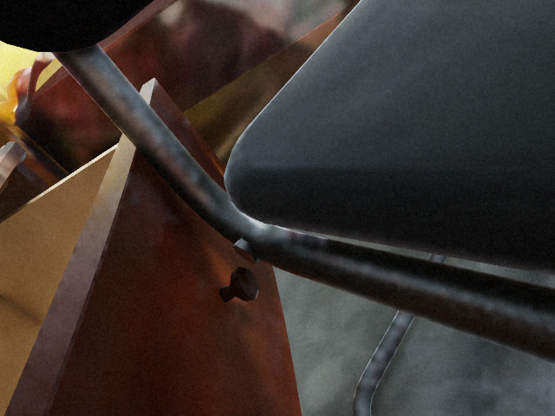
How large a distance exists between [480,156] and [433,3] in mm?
145

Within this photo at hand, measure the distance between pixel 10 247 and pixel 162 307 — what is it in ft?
1.12

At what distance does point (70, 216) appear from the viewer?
1.432 feet

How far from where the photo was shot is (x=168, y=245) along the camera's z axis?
0.23 meters

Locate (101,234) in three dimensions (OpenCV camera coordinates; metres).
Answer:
(-0.079, 0.012, 0.191)

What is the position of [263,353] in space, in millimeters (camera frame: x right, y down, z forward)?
(-9, 92, 268)

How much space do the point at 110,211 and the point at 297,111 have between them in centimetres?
10.5

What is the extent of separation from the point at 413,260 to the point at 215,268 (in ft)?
0.45

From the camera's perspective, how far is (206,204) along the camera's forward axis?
10.18 inches

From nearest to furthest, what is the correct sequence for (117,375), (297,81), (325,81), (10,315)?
(117,375)
(325,81)
(297,81)
(10,315)

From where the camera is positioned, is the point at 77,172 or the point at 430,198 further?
the point at 77,172

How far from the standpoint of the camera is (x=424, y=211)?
4.92 inches

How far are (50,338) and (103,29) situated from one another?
0.15 meters

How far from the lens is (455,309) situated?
0.478ft

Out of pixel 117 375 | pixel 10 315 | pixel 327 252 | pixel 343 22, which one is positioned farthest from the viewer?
pixel 10 315

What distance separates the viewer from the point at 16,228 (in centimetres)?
43.7

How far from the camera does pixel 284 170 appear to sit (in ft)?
0.59

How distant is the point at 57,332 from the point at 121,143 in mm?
161

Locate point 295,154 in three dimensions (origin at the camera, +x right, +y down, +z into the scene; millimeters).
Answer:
(8, -23, 183)

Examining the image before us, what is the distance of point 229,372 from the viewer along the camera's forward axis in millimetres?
219

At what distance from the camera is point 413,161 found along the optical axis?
133 mm

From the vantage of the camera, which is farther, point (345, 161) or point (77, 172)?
point (77, 172)

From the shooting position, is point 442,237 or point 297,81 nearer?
point 442,237
